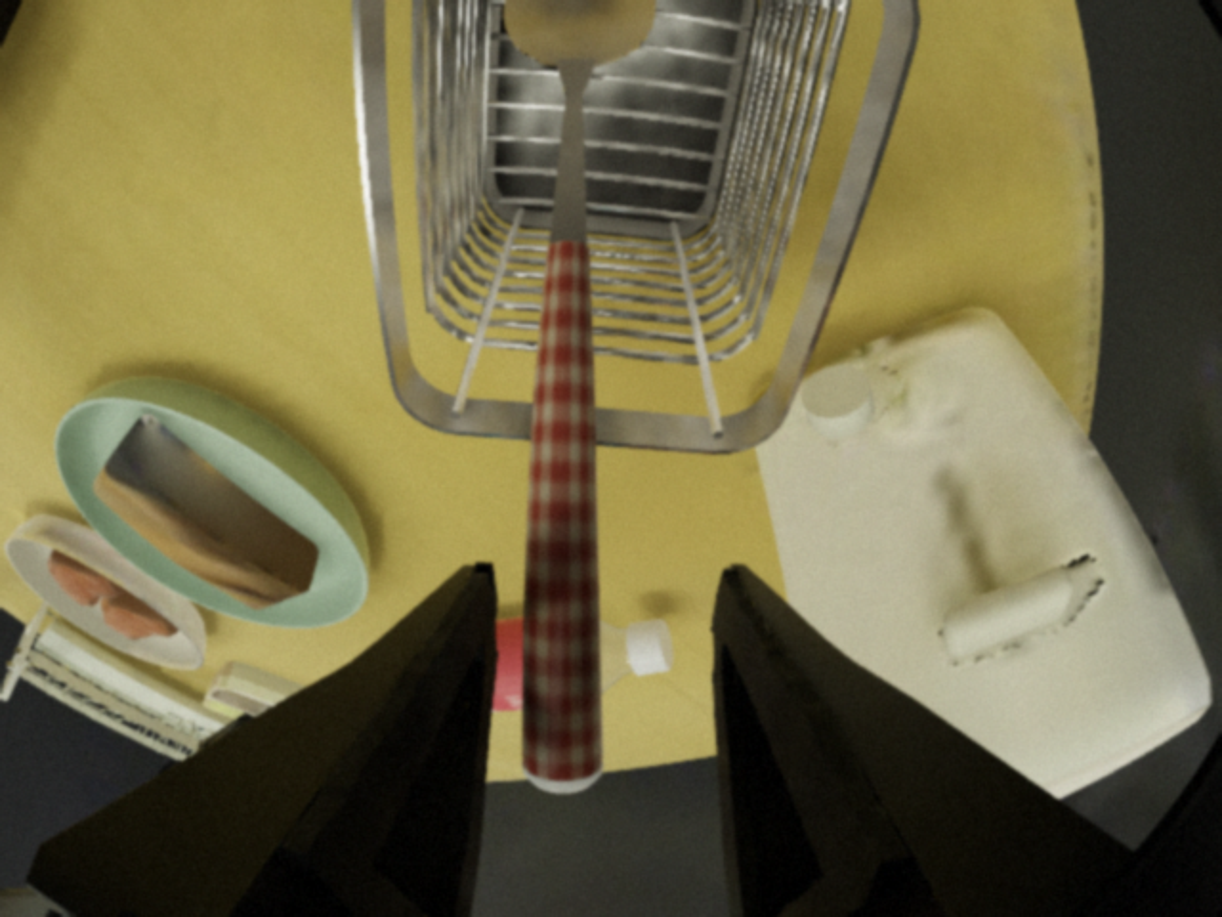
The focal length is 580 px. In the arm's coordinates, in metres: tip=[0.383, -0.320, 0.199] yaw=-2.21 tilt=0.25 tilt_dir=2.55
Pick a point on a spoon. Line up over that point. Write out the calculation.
Spoon: at (569, 386)
Where the gripper would land: (607, 259)
Offset right in the image: about -0.006 m
Offset up in the image: about 0.029 m, ignoring height (the point only appears below the landing spot because of the viewpoint)
Image right, in the arm's axes = (cos(yaw), sin(yaw)) = (cos(-2.21), sin(-2.21)) = (-0.597, -0.803)
Image up, in the arm's axes = (-sin(yaw), cos(yaw)) = (0.803, -0.597)
Move = offset right * image right + offset up * image up = -0.006 * (-0.597, -0.803) + 0.029 * (0.803, -0.597) = (0.027, -0.012) m
Goal = tip + move = (0.383, -0.320) + (0.027, -0.012) = (0.410, -0.332) m
Distance to move = sqrt(0.027^2 + (-0.012)^2) = 0.030 m
Already lined up (within 0.02 m)? 0.030 >= 0.02, so no
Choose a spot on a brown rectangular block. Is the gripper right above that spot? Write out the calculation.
Brown rectangular block: at (168, 499)
Where the gripper would land: (607, 259)
Offset right in the image: about -0.212 m
Offset up in the image: about -0.089 m
Image right, in the arm's axes = (cos(yaw), sin(yaw)) = (cos(-2.21), sin(-2.21)) = (-0.597, -0.803)
Image up, in the arm's axes = (-sin(yaw), cos(yaw)) = (0.803, -0.597)
Move = offset right * image right + offset up * image up = -0.212 * (-0.597, -0.803) + (-0.089) * (0.803, -0.597) = (0.055, 0.223) m
Goal = tip + move = (0.383, -0.320) + (0.055, 0.223) = (0.438, -0.097) m
Distance to move = sqrt(0.055^2 + 0.223^2) = 0.230 m
Lined up (within 0.02 m)? 0.230 >= 0.02, so no
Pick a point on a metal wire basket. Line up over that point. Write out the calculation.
Metal wire basket: at (692, 46)
Where the gripper would land: (607, 259)
Offset right in the image: about 0.023 m
Offset up in the image: about 0.072 m
Image right, in the arm's axes = (cos(yaw), sin(yaw)) = (cos(-2.21), sin(-2.21)) = (-0.597, -0.803)
Image up, in the arm's axes = (-sin(yaw), cos(yaw)) = (0.803, -0.597)
Move = offset right * image right + offset up * image up = 0.023 * (-0.597, -0.803) + 0.072 * (0.803, -0.597) = (0.044, -0.061) m
Goal = tip + move = (0.383, -0.320) + (0.044, -0.061) = (0.427, -0.381) m
Distance to move = sqrt(0.044^2 + (-0.061)^2) = 0.075 m
Already lined up (within 0.02 m)? 0.075 >= 0.02, so no
